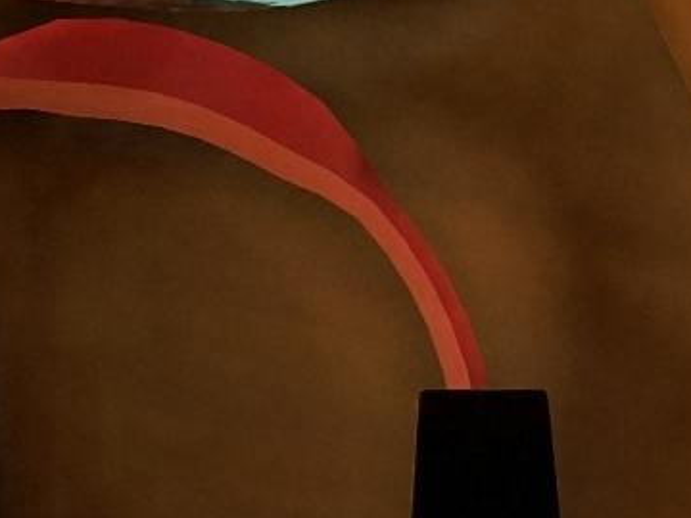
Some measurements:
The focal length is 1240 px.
Looking through the camera, the red wristband at pixel (68, 58) is about 118 mm away.
From the viewpoint of this photo, the point at (369, 52) is 160 mm away.
Straight-line distance, the point at (394, 386) to the red wristband at pixel (68, 58): 60 mm.
